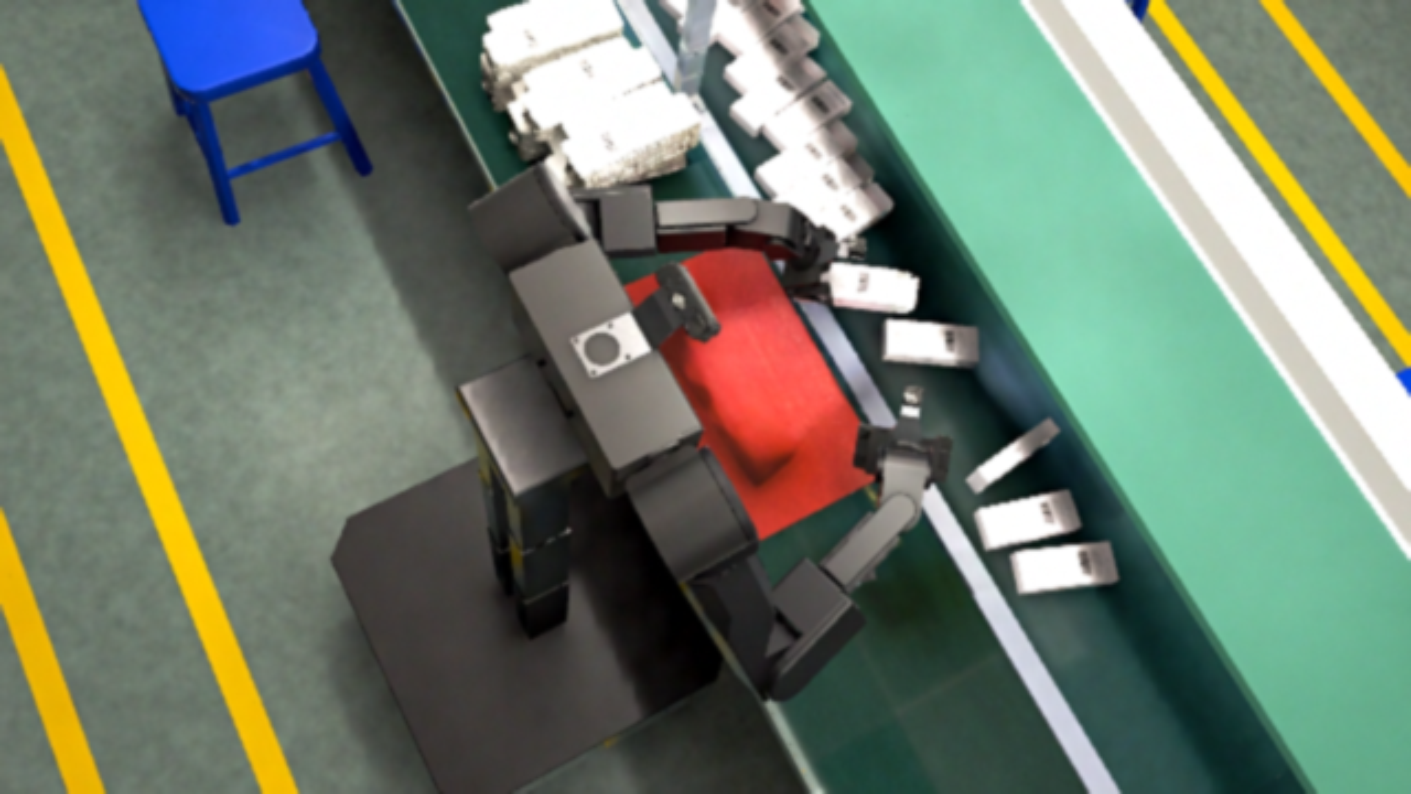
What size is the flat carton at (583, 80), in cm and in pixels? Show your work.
Physical span ≈ 22.5 cm
Endpoints: (527, 107), (647, 51)
Apparent span = √((647 − 527)² + (107 − 51)²) = 132 px
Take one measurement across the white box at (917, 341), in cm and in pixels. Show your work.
Physical span ≈ 16.2 cm
Endpoints: (882, 339), (978, 347)
Apparent span = √((978 − 882)² + (347 − 339)²) = 96 px
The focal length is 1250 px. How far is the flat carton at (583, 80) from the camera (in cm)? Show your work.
Distance = focal length × physical span ÷ apparent span = 1250 × 22.5 ÷ 132 = 213.1 cm
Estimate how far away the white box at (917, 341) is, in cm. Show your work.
Distance = focal length × physical span ÷ apparent span = 1250 × 16.2 ÷ 96 = 210.9 cm
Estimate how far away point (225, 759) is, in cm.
245.1
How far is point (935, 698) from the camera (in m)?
1.89
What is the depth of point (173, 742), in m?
2.45
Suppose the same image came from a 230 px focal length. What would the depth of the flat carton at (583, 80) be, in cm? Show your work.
Distance = focal length × physical span ÷ apparent span = 230 × 22.5 ÷ 132 = 39.2 cm
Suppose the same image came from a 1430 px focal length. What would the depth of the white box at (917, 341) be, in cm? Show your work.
Distance = focal length × physical span ÷ apparent span = 1430 × 16.2 ÷ 96 = 241.3 cm
